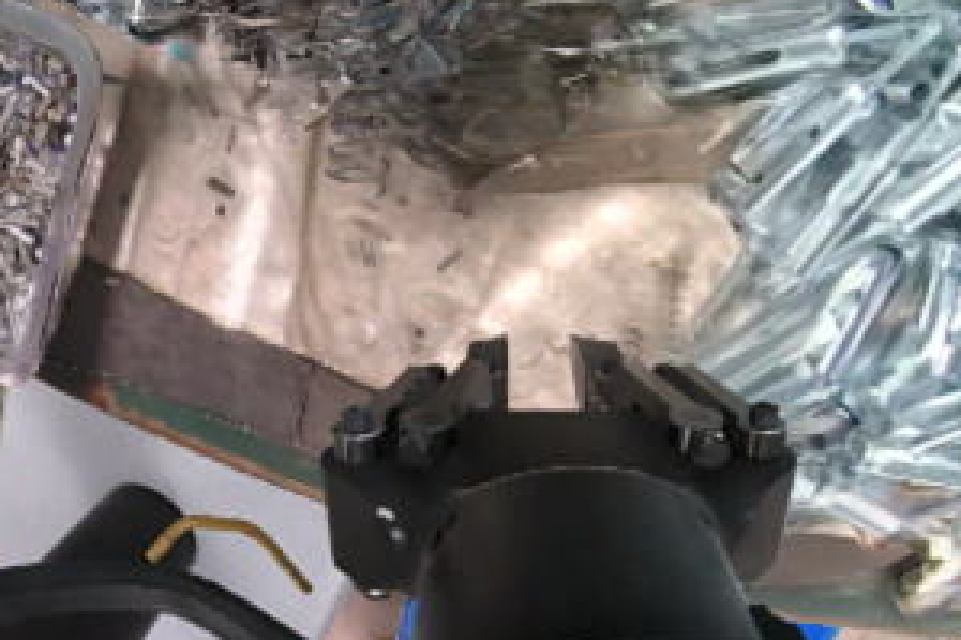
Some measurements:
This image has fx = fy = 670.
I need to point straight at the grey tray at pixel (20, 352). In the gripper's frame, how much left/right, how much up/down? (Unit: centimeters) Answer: 24.4cm to the left / 1.6cm down
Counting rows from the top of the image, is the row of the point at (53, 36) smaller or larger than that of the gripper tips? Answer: smaller
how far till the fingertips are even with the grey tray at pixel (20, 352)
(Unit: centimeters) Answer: 1.9cm
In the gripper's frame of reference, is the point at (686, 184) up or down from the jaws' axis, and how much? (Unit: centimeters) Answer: 5.2cm up
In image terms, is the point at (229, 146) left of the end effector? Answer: yes
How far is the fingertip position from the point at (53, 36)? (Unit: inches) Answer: 9.5in
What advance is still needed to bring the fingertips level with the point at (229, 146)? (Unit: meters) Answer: 0.041m
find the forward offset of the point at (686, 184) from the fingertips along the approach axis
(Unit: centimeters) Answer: 4.8cm
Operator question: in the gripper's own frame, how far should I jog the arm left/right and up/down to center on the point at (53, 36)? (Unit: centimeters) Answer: 20.6cm to the left / 12.5cm up
